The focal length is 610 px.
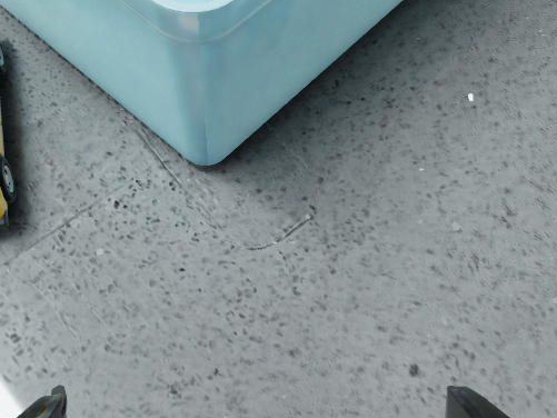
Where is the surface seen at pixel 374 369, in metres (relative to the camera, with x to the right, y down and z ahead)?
(0.037, 0.061, 0.230)

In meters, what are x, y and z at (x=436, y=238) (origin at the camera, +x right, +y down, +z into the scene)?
(0.067, 0.013, 0.259)

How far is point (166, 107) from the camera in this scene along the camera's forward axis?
23.4cm

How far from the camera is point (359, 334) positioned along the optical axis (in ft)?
0.777

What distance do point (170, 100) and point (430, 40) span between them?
0.492 feet

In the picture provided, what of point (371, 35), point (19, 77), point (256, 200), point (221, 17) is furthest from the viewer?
point (371, 35)

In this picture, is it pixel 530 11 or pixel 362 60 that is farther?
pixel 530 11

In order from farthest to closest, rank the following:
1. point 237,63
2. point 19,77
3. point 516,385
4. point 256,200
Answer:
point 19,77 → point 256,200 → point 516,385 → point 237,63

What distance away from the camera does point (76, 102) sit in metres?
0.279

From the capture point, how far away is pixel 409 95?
11.56 inches

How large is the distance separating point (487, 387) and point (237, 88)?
0.480ft

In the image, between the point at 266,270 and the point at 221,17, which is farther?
the point at 266,270

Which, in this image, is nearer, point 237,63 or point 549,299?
point 237,63

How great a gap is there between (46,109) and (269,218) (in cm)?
11.2

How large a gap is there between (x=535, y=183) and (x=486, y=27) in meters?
0.092

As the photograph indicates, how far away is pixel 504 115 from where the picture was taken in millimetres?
292

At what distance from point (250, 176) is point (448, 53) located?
0.397 ft

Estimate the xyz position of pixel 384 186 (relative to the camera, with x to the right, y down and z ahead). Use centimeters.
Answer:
(4.6, -1.0, 26.9)

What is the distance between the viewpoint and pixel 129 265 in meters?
0.244

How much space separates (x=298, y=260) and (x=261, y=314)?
2.7cm

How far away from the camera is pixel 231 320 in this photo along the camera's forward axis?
0.774ft

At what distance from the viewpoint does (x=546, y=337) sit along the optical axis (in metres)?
0.241

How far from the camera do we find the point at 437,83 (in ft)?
0.977
